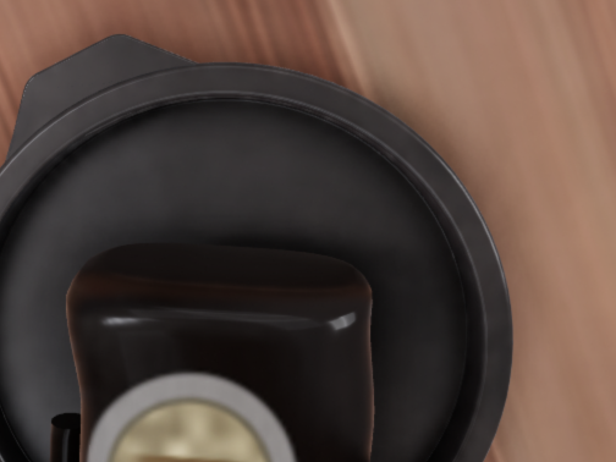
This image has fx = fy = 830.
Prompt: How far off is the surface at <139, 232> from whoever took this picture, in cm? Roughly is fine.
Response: Around 10 cm.

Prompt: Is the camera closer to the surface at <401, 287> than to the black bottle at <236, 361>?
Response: No

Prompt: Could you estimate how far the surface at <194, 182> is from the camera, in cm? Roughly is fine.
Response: Depth: 10 cm.

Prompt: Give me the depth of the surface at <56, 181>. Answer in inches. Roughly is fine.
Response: I'd say 4 in.

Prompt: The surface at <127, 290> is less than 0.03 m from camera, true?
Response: No

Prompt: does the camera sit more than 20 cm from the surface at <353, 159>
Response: No

